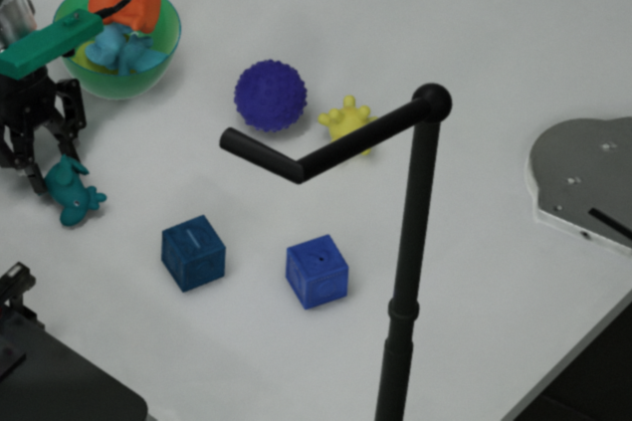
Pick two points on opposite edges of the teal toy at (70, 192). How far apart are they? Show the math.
Actual size ≈ 6.6 cm
Edge pixels: (52, 166), (86, 213)
Size in the image = √((86 − 52)² + (213 − 166)²) = 58 px
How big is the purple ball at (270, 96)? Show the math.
Actual size ≈ 8.1 cm
Edge pixels: (250, 67), (290, 124)
Size in the image = √((290 − 250)² + (124 − 67)²) = 70 px
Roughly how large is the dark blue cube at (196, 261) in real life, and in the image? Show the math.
Actual size ≈ 7.4 cm
Edge pixels: (181, 223), (205, 283)
Size in the image = √((205 − 181)² + (283 − 223)²) = 65 px
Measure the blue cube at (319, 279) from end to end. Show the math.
Actual size ≈ 7.4 cm
Edge pixels: (306, 240), (327, 302)
Size in the image = √((327 − 306)² + (302 − 240)²) = 65 px
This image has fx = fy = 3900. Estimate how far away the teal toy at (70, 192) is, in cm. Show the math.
Depth = focal length × actual size / size in the image = 3900 × 6.6 / 58 = 443.8 cm
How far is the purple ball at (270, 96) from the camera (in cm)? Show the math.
Depth = focal length × actual size / size in the image = 3900 × 8.1 / 70 = 451.3 cm
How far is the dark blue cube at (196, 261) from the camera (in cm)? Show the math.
Depth = focal length × actual size / size in the image = 3900 × 7.4 / 65 = 444.0 cm
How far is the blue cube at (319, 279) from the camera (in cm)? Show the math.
Depth = focal length × actual size / size in the image = 3900 × 7.4 / 65 = 444.0 cm
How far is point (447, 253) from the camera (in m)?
4.462
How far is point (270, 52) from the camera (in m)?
4.664
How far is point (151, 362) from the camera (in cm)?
435.0
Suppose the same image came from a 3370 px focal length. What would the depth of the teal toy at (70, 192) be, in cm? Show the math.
Depth = focal length × actual size / size in the image = 3370 × 6.6 / 58 = 383.5 cm
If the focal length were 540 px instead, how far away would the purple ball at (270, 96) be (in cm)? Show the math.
Depth = focal length × actual size / size in the image = 540 × 8.1 / 70 = 62.5 cm
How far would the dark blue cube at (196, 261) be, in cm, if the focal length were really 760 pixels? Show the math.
Depth = focal length × actual size / size in the image = 760 × 7.4 / 65 = 86.5 cm
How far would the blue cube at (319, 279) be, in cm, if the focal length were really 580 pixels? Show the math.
Depth = focal length × actual size / size in the image = 580 × 7.4 / 65 = 66.0 cm
